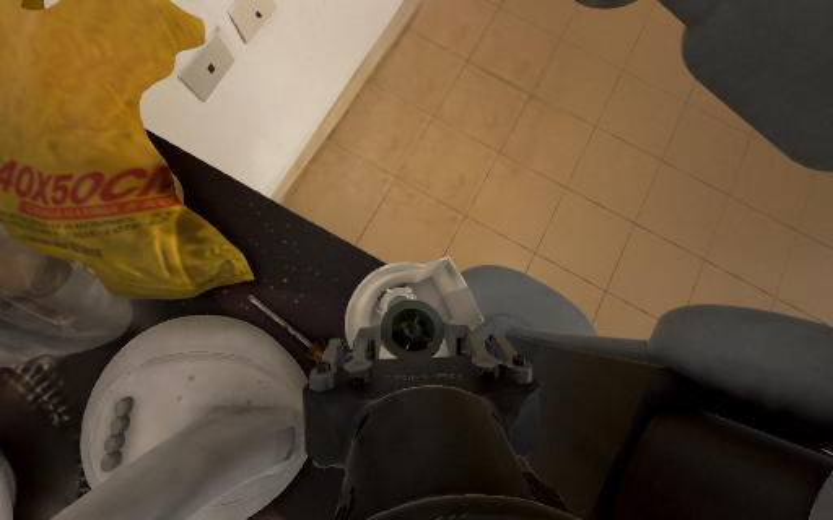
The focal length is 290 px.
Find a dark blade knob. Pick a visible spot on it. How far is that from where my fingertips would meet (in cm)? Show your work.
Where the fingertips would meet: at (412, 325), depth ≈ 23.0 cm
Dark blade knob: at (404, 319), depth ≈ 23.7 cm
Forward = object depth - fingertip depth = 23.7 - 23.0 = 0.7 cm
Right of the fingertips ≈ -0.7 cm
Down from the fingertips ≈ -0.3 cm
Straight-line distance = √(forward² + right² + down²) = √(0.7² + (-0.7)² + (-0.3)²) = 1.0 cm
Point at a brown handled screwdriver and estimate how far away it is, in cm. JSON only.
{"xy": [321, 346], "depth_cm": 33.6}
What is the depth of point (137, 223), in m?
0.279
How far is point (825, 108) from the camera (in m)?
0.159
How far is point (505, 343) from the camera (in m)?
0.138
